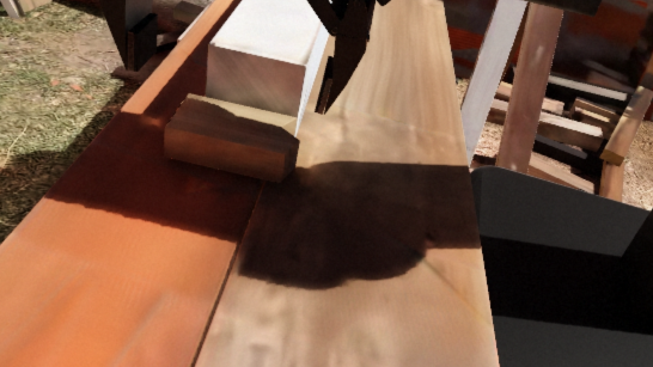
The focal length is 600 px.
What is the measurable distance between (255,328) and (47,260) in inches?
3.66

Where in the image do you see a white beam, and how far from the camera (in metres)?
(290, 36), 0.362 metres

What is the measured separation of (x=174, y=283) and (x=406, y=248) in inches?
4.57

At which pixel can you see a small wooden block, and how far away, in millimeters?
(262, 138), 324 millimeters

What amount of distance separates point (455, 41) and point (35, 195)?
1485mm

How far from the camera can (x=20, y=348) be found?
0.219 m

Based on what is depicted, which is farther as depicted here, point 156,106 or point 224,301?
point 156,106

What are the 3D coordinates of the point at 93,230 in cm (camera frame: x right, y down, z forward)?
(-10.5, 2.1, 27.5)

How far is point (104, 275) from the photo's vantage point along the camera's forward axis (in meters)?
0.254

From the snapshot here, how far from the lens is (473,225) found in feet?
1.083

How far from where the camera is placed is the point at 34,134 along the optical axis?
148.3 cm

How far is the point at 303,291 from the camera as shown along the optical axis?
0.267 metres

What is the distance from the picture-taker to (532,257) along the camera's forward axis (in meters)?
1.000

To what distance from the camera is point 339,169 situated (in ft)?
1.154

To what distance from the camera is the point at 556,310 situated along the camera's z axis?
90.4 cm

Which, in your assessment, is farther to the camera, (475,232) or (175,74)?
(175,74)

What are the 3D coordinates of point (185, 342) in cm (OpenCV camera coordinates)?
(-5.5, 6.2, 23.4)

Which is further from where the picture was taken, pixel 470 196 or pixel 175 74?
pixel 175 74

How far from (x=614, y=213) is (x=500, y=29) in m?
0.475
